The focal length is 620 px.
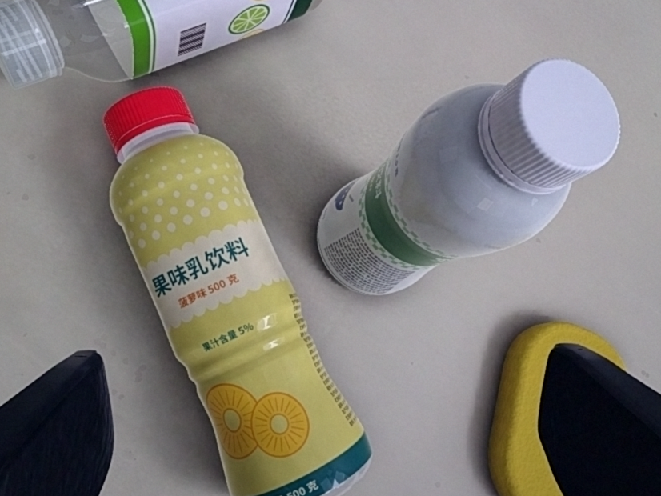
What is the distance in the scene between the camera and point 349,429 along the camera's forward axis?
265 mm

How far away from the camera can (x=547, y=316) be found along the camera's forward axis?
379 millimetres

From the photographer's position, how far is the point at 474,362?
0.356 meters

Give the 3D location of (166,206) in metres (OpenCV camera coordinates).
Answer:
(-0.070, -0.018, 0.261)

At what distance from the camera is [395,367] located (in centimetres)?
34.0

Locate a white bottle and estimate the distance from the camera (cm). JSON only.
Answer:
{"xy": [376, 220], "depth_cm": 27.2}

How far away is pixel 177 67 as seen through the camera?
0.339 meters

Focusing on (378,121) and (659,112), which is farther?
(659,112)

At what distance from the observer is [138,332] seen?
0.302 metres

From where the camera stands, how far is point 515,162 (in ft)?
0.645

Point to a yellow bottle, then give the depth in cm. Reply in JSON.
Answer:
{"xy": [270, 377], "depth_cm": 25.6}

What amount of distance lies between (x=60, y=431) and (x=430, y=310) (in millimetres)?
277

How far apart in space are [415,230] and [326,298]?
10.6 centimetres

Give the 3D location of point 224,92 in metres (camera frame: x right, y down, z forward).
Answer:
(-0.060, -0.088, 0.345)

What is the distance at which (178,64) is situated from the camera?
340 mm

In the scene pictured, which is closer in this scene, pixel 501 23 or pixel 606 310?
pixel 606 310

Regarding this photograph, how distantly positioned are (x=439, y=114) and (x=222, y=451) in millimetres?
165

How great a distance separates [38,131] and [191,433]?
0.553ft

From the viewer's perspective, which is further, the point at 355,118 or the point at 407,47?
the point at 407,47
